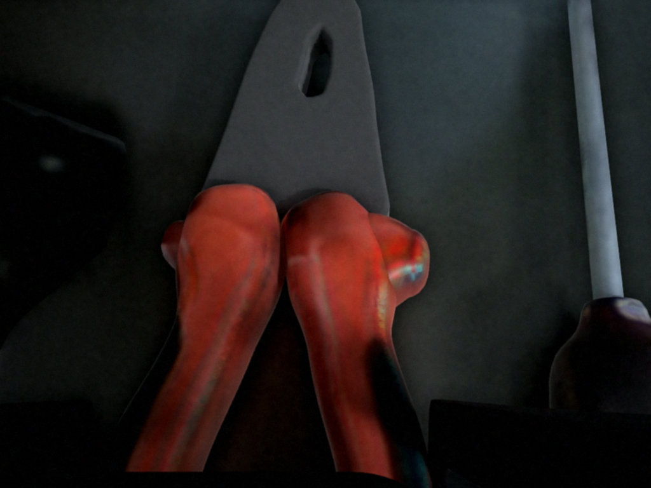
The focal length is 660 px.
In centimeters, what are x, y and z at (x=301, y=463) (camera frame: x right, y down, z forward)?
(-0.5, 4.2, 12.7)

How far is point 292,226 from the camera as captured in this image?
0.398ft

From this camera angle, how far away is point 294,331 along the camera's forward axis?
0.14 meters

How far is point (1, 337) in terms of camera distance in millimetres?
135

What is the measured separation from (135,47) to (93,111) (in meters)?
0.02

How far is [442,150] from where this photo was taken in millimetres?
155

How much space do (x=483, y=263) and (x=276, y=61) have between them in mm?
63

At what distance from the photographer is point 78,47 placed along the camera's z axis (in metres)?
0.17

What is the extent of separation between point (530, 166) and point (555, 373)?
0.176 feet

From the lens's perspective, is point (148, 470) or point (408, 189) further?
point (408, 189)

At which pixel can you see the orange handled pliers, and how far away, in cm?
(273,219), 12.2 cm

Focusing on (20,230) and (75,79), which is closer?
(20,230)

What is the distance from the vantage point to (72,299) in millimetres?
139

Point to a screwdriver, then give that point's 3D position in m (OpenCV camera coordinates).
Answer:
[590,368], at (0.046, 0.022, 0.115)

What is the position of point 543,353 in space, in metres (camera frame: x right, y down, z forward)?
(0.045, 0.023, 0.136)

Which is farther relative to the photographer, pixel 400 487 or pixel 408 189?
pixel 408 189

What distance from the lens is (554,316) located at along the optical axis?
0.14 m

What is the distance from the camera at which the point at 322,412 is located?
0.11 m

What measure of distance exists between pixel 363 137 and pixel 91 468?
80mm
